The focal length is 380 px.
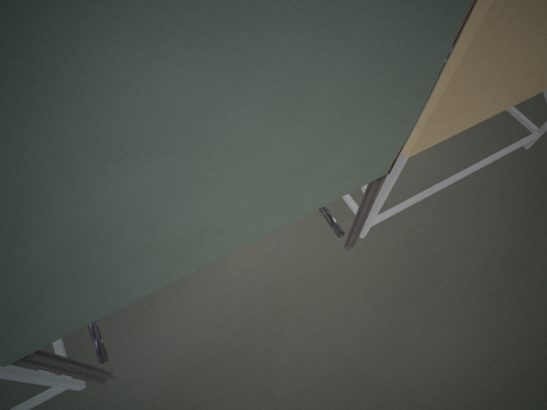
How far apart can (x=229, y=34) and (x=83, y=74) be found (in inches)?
7.97

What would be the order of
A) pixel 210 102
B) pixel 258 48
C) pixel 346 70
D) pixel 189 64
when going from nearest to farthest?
1. pixel 189 64
2. pixel 258 48
3. pixel 210 102
4. pixel 346 70

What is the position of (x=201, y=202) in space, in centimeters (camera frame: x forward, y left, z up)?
(84.2, 15.8, 0.6)

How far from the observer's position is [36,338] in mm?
959

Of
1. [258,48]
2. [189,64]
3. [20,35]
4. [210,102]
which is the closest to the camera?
[20,35]

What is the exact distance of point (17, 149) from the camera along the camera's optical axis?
1.678ft

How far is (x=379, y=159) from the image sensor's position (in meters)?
1.169

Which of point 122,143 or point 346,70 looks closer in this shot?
point 122,143

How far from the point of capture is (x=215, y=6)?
49.5 cm

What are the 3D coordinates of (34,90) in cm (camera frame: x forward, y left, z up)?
(46.1, 28.9, 13.8)

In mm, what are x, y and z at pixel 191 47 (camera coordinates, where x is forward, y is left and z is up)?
(526, 113, 218)

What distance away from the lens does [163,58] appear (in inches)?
20.32

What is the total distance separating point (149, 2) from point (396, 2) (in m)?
0.432

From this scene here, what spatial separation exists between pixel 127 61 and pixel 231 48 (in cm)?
15.0

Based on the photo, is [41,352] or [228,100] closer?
[228,100]

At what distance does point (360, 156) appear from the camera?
1076 mm

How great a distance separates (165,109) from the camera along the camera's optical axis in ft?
1.925

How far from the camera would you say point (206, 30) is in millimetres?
517

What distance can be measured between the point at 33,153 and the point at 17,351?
2.273ft

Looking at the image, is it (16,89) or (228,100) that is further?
(228,100)

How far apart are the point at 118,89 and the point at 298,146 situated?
438 mm

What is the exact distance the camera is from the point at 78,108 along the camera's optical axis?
1.674ft

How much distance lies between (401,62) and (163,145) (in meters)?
0.529
